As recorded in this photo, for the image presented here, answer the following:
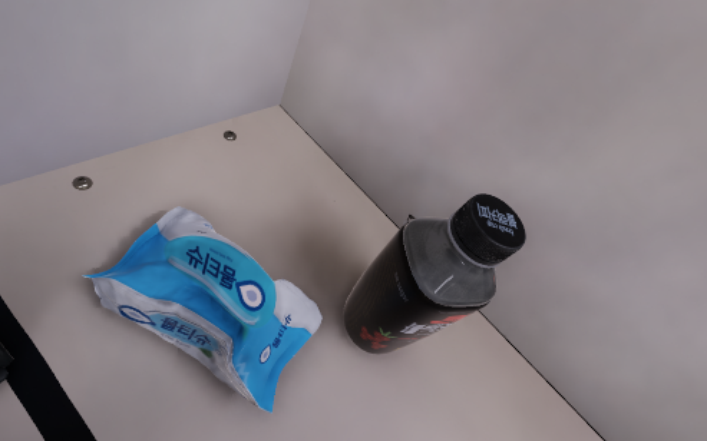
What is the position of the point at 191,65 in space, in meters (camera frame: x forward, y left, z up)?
(0.307, 0.139, 0.133)

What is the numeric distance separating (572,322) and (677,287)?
0.278ft

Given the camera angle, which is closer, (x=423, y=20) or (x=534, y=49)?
(x=534, y=49)

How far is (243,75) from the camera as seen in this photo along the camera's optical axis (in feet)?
1.180

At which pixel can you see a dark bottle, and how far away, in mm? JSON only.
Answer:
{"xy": [395, 307], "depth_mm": 236}

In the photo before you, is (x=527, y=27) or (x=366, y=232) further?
(x=366, y=232)

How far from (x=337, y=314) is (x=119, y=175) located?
22.3 centimetres

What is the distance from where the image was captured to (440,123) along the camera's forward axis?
0.317m

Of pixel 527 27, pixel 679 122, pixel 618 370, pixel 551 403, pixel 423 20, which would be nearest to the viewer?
pixel 679 122

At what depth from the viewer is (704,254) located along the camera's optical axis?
9.33 inches

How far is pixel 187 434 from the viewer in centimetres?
22.7

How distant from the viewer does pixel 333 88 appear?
377 mm

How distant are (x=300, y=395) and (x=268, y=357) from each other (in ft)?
0.172

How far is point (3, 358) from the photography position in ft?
0.671

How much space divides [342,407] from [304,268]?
118mm

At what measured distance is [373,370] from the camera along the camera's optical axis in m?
0.298

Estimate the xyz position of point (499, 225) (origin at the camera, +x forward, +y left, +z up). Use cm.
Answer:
(19.9, -8.1, -0.3)

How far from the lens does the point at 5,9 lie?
194 mm
